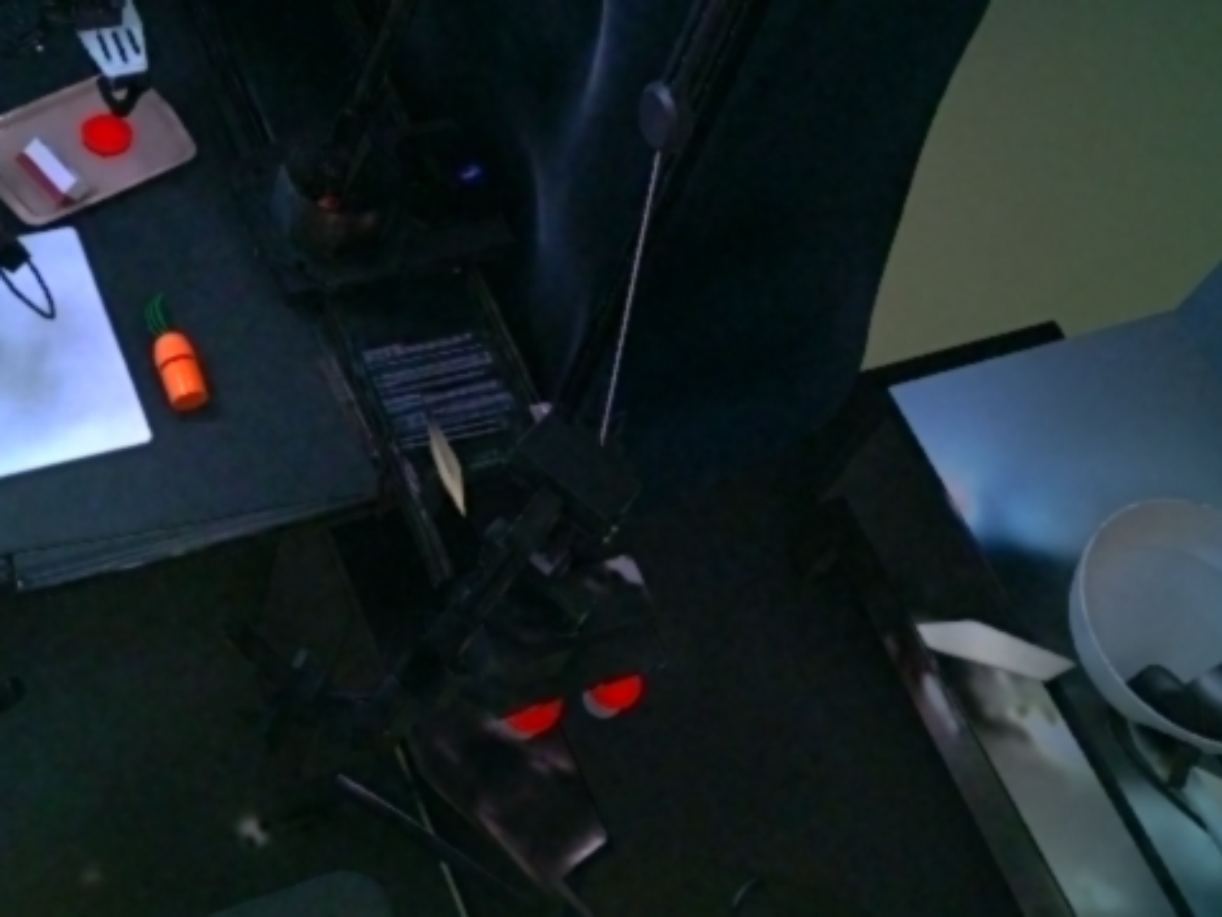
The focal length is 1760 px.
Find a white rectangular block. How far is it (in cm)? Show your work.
Pixel: (54, 161)
Opposite edges: (32, 142), (81, 196)
Span in the image = sqrt((81 - 32)**2 + (196 - 142)**2) = 73 px
Physical span ~ 7.7 cm
Distance = focal length * physical span / span in the image = 1760 * 7.7 / 73 = 185.6 cm
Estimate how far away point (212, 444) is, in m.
1.80
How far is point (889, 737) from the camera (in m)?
1.98
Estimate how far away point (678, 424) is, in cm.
173.0
